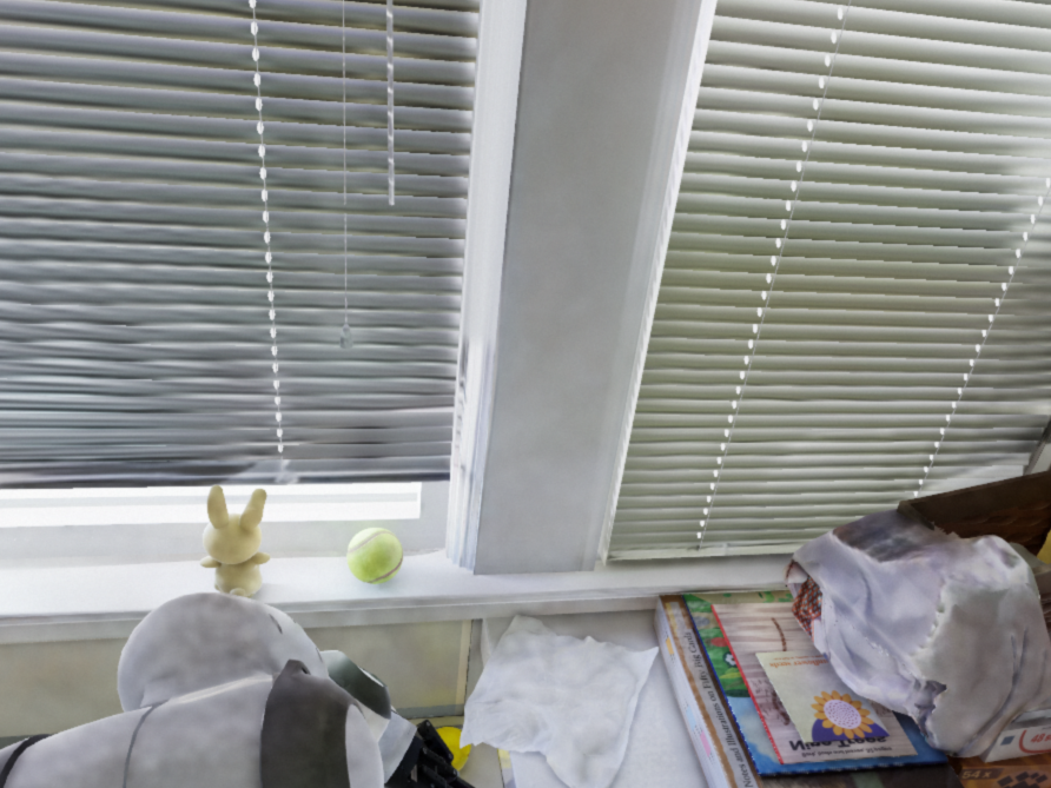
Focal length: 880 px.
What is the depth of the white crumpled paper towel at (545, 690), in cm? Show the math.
True size ≈ 17.8 cm
Edges: (485, 666), (630, 726)
Apparent size = √((630 − 485)² + (726 − 666)²) = 157 px
Distance from the camera = focal length × true size / apparent size = 880 × 17.8 / 157 = 99.8 cm
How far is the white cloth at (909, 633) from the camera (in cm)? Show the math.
True size ≈ 22.1 cm
Edges: (848, 686), (1011, 547)
Apparent size = √((1011 − 848)² + (686 − 547)²) = 214 px
Distance from the camera = focal length × true size / apparent size = 880 × 22.1 / 214 = 90.9 cm
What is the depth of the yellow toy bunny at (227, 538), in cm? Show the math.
True size ≈ 6.0 cm
Edges: (202, 536), (261, 543)
Apparent size = √((261 − 202)² + (543 − 536)²) = 59 px
Distance from the camera = focal length × true size / apparent size = 880 × 6.0 / 59 = 89.5 cm
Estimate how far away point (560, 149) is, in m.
0.78
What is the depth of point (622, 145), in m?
0.79
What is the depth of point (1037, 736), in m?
0.92
